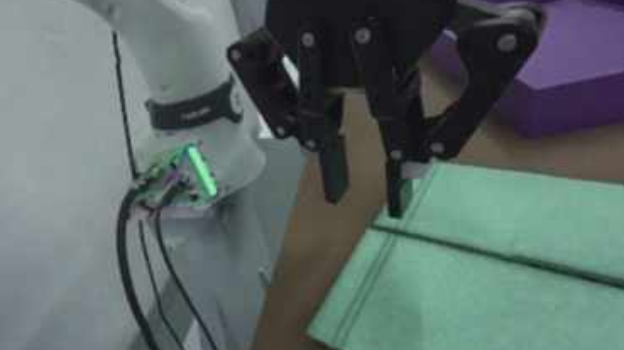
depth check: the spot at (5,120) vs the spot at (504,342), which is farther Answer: the spot at (5,120)
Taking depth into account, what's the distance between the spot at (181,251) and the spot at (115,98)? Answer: 23.6 inches
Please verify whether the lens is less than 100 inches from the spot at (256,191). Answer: yes
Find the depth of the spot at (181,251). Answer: 22.7 inches
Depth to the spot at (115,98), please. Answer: 37.3 inches
